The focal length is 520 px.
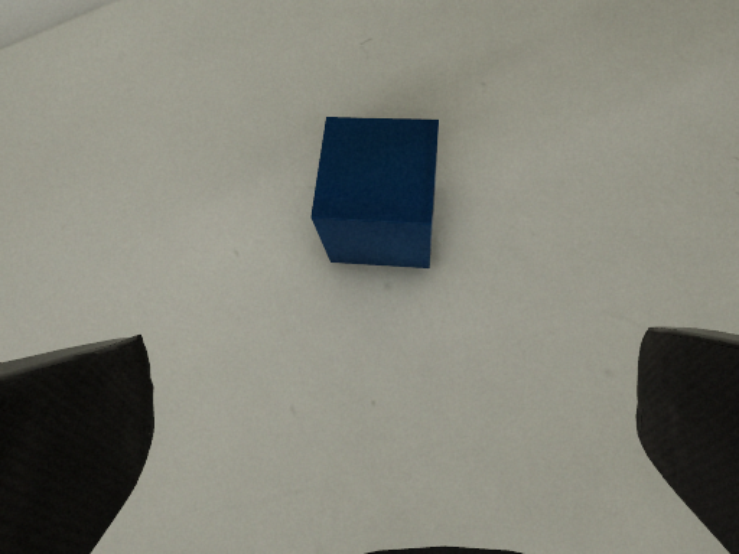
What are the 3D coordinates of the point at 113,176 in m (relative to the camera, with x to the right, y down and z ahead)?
(-0.144, -0.056, 0.292)

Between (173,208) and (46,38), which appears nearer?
(173,208)

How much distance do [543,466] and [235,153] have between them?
221mm

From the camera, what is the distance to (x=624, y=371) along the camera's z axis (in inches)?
9.05

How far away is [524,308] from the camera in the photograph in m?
0.24

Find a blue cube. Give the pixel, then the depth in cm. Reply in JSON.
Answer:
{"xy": [374, 196], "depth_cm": 21.4}

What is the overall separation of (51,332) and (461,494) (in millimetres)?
213

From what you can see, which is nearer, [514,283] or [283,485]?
[283,485]

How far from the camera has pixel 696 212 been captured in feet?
0.83

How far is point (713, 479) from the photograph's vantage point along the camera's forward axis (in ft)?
0.25

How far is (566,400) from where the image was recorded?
0.748 feet

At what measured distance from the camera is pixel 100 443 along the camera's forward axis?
7.9cm

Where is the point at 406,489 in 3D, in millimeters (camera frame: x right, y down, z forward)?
(16, 91, 222)

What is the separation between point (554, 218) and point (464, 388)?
0.316 feet

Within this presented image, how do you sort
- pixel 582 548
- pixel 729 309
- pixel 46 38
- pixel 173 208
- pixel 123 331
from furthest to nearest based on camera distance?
pixel 46 38
pixel 173 208
pixel 123 331
pixel 729 309
pixel 582 548

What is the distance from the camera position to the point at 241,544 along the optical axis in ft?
0.72

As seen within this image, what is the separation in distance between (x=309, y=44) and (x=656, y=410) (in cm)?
28.7

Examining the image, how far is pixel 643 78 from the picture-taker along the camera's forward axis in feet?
0.92
